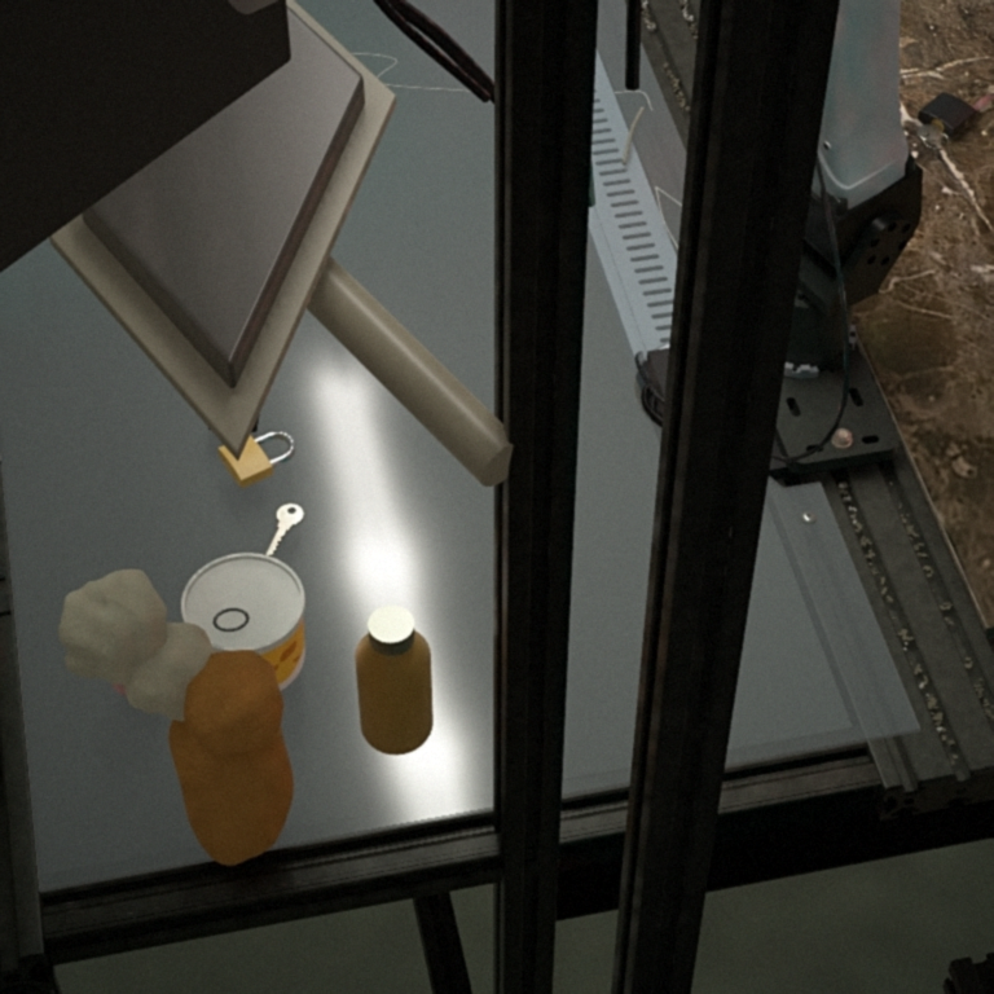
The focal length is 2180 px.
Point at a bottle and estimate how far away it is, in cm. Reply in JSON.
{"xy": [405, 678], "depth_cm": 113.1}
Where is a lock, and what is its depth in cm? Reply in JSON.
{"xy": [251, 461], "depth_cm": 130.2}
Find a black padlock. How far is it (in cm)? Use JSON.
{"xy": [949, 118], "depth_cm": 151.4}
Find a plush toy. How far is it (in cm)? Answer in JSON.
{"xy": [240, 757], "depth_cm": 106.8}
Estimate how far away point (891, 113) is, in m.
1.214
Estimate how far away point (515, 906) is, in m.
1.182
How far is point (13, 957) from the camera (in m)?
1.123
